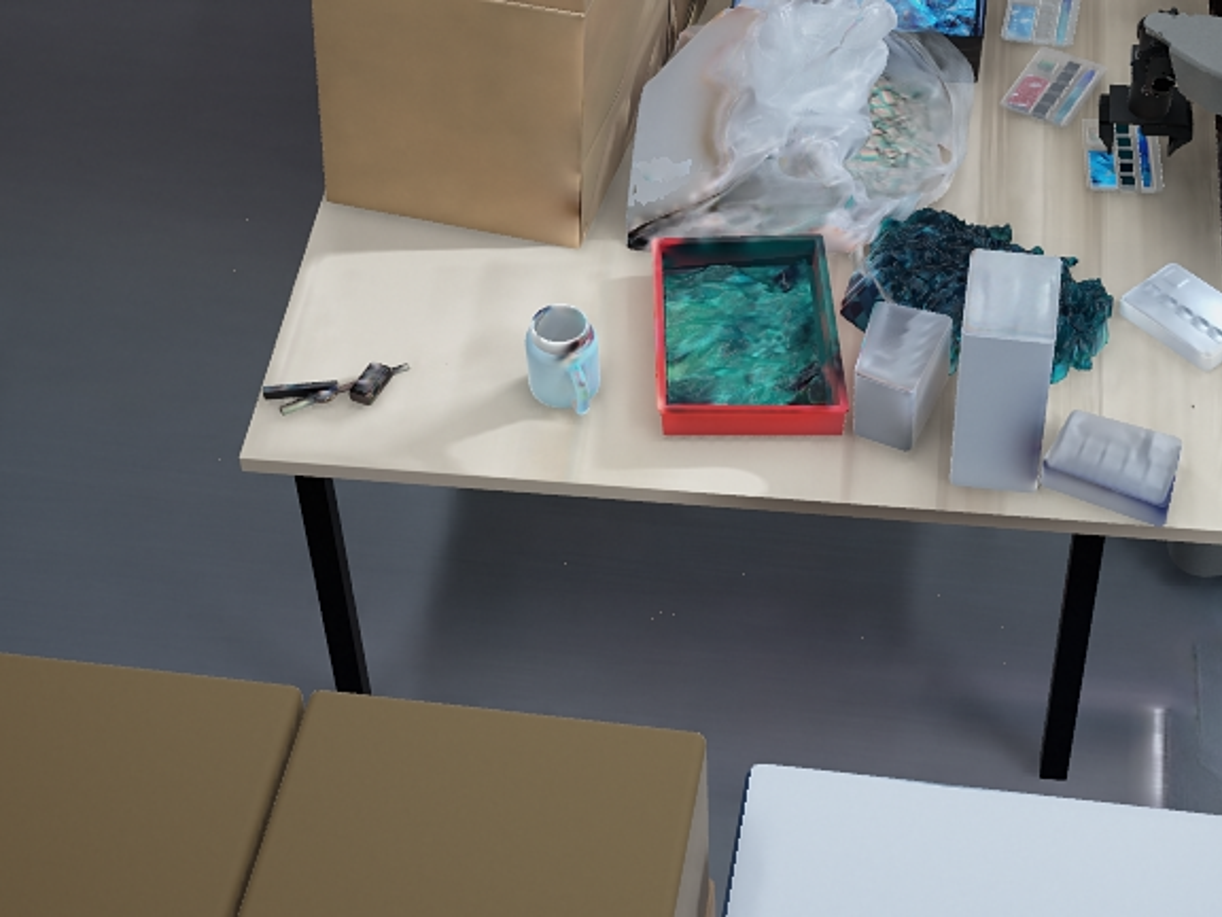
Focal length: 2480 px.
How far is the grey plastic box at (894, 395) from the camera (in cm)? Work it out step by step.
True span: about 17.5 cm
Edge pixels: (881, 443), (919, 310)
Span in the image = sqrt((919 - 881)^2 + (443 - 310)^2) = 138 px
Depth = focal length * true span / span in the image = 2480 * 17.5 / 138 = 314.5 cm
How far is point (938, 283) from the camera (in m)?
3.216
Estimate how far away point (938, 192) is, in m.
3.377
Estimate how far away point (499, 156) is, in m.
3.242
